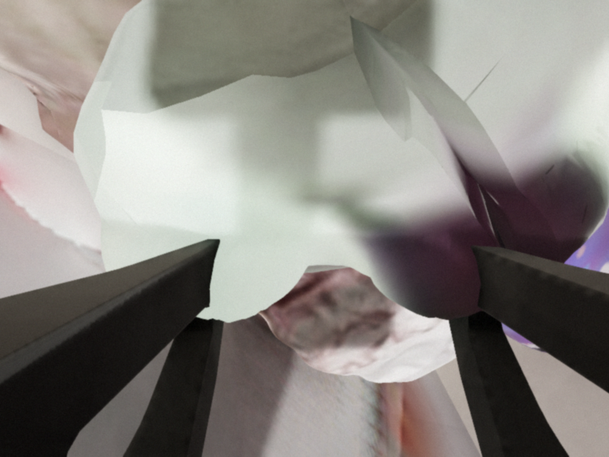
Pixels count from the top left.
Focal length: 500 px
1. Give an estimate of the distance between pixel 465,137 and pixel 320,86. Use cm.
approximately 2.9 centimeters
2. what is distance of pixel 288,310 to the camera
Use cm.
approximately 24.7 centimeters
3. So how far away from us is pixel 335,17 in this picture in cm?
approximately 7.6 centimeters
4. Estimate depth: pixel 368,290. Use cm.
approximately 23.5 centimeters
